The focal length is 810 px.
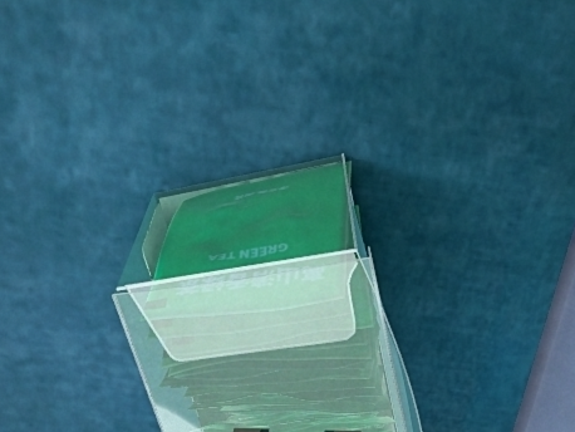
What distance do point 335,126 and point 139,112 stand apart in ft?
0.305

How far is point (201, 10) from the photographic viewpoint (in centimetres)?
36.3

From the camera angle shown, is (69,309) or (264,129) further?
(69,309)

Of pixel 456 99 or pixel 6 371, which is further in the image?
pixel 6 371

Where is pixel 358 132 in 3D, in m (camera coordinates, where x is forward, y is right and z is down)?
(0.387, 0.034, -0.040)

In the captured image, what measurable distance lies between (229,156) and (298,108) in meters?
0.041

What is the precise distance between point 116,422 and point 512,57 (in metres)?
0.289

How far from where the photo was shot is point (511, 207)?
403mm

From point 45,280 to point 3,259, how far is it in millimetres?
24

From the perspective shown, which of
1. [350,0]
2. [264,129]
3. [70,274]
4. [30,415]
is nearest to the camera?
[350,0]

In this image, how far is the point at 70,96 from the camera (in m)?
0.379

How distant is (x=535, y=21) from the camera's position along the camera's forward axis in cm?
36.5

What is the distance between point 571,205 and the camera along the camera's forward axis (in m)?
0.403

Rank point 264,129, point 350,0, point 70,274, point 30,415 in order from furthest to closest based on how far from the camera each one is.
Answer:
point 30,415, point 70,274, point 264,129, point 350,0

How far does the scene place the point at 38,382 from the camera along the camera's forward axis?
1.465ft

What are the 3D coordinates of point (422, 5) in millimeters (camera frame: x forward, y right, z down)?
(362, 60, -94)

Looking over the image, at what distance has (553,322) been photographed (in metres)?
0.681

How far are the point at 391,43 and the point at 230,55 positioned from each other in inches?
2.89

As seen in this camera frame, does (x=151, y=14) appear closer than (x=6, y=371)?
Yes

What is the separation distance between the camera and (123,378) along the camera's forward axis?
0.446 metres

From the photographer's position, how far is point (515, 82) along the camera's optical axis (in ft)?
1.236

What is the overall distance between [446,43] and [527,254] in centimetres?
11.9

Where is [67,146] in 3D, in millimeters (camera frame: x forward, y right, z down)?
(389, -106, -34)
